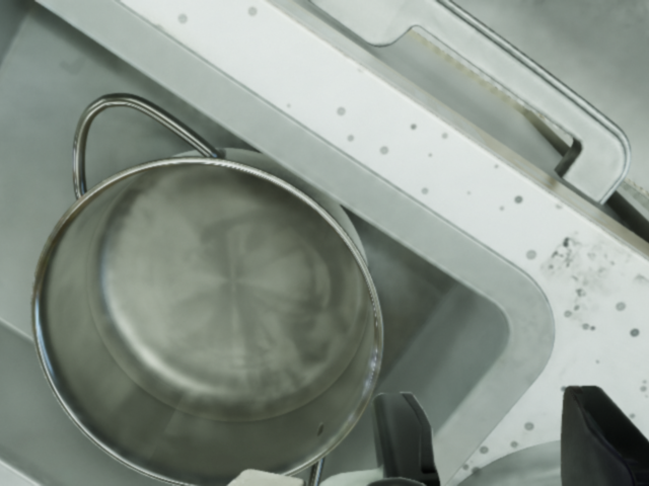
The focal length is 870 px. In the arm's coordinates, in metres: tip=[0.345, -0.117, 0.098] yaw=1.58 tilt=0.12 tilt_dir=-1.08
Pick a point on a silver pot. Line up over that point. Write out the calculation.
Silver pot: at (212, 287)
Going straight down, the gripper lands at: (449, 244)
Error right in the picture ~ -0.095 m
Error up in the picture ~ -0.038 m
Picture right, in the arm's axes = (cos(yaw), sin(yaw)) = (cos(1.58), sin(1.58)) = (-0.009, 1.000)
Picture up, in the arm's axes = (-sin(yaw), cos(yaw)) = (-1.000, -0.009)
Move = error right * picture right + error up * picture up = -0.095 * (-0.009, 1.000) + (-0.038) * (-1.000, -0.009) = (0.039, -0.095) m
Target = tip + move = (0.345, -0.117) + (0.039, -0.095) = (0.384, -0.212) m
Distance to move = sqrt(0.039**2 + (-0.095)**2) = 0.103 m
Lined up already (within 0.02 m)? 0.103 >= 0.02, so no
